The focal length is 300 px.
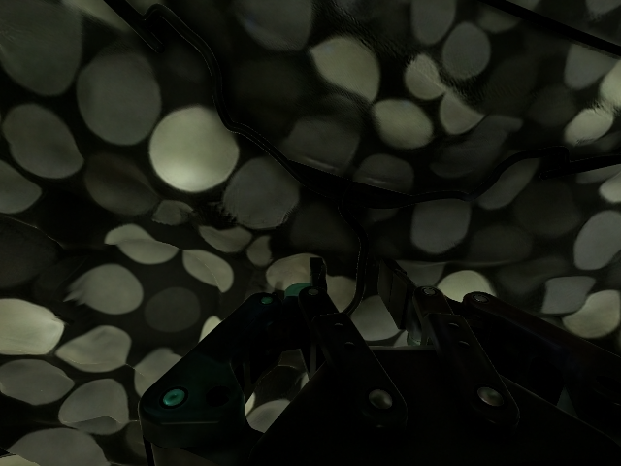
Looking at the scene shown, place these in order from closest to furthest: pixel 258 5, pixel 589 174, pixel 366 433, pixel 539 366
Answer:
1. pixel 366 433
2. pixel 539 366
3. pixel 258 5
4. pixel 589 174

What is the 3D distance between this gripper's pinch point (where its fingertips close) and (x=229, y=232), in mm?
76

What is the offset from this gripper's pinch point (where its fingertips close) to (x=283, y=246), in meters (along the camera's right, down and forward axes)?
(-0.039, -0.014, 0.021)

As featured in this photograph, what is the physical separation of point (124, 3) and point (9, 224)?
0.163 metres

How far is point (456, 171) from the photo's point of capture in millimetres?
187

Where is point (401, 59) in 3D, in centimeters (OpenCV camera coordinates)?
(4.8, -9.1, 15.7)

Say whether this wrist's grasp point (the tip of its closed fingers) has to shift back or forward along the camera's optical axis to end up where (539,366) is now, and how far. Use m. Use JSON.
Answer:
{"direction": "back", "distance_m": 0.064}

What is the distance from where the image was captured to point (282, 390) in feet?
0.840

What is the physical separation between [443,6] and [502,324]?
16.5cm

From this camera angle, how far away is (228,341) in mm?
89

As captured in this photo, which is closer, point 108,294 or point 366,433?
point 366,433

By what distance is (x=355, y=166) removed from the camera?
0.590 ft

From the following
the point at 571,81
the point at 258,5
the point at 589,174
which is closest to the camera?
the point at 258,5

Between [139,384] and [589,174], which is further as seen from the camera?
[139,384]

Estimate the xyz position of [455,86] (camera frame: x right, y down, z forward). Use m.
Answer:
(0.079, -0.079, 0.162)

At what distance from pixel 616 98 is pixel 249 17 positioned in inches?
8.62

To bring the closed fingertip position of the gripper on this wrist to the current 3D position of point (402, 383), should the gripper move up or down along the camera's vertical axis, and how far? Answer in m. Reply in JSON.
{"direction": "down", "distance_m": 0.017}

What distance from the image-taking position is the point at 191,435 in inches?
2.60

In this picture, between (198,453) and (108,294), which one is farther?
(108,294)

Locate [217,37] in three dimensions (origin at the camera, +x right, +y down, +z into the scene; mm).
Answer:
(-48, -101, 154)

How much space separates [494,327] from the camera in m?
0.121

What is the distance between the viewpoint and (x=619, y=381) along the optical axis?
7.8 centimetres

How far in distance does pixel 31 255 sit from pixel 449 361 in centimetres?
25.1

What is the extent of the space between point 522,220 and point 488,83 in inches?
3.61

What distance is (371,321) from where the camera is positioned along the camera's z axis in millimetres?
228

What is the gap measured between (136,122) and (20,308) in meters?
0.157

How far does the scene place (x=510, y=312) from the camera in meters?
0.109
